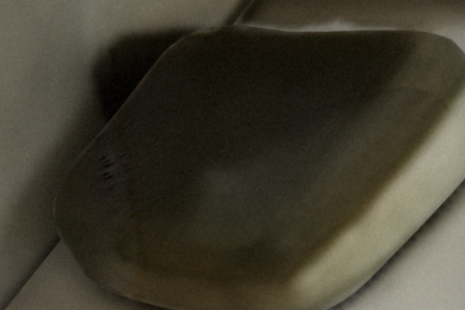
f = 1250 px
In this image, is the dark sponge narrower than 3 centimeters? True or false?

False

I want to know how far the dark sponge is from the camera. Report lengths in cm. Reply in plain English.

The scene depth at the dark sponge is 19.6 centimeters.

